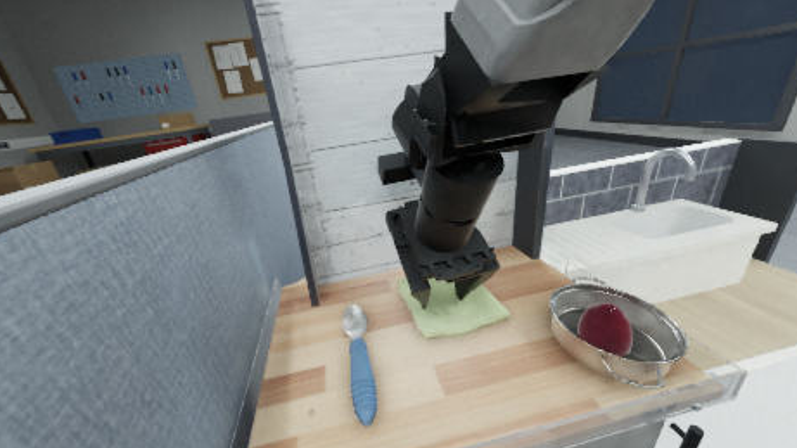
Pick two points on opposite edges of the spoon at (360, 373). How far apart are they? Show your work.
Actual span: about 13.8 cm
Edge pixels: (352, 304), (367, 426)
Span in the image = sqrt((367 - 352)^2 + (426 - 304)^2) = 123 px
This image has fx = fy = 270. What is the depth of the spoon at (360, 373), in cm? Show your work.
Depth = focal length * actual span / span in the image = 270 * 13.8 / 123 = 30.3 cm
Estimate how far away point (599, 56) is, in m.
0.12
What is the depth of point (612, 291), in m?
0.29
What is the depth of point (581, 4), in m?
0.10
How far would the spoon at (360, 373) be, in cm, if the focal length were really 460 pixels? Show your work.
Depth = focal length * actual span / span in the image = 460 * 13.8 / 123 = 51.6 cm
